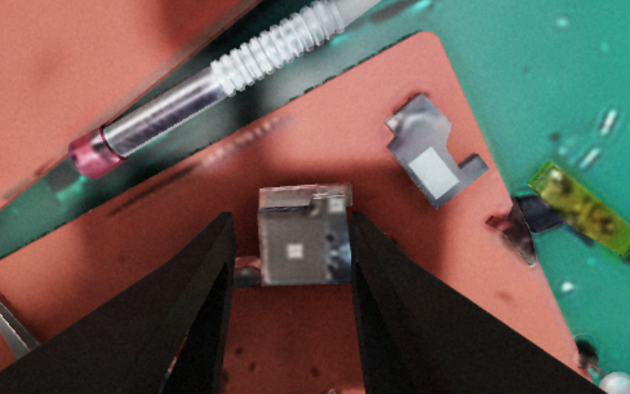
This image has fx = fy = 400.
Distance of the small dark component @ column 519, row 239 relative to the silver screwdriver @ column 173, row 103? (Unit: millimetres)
112 millimeters.

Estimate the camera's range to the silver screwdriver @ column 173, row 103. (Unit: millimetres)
107 millimeters.

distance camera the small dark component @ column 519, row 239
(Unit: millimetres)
128 millimeters.

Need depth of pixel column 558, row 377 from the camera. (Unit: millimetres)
51 millimeters.

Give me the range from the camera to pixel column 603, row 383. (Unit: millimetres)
130 millimeters.

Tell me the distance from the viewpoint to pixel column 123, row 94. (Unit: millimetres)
111 millimeters.

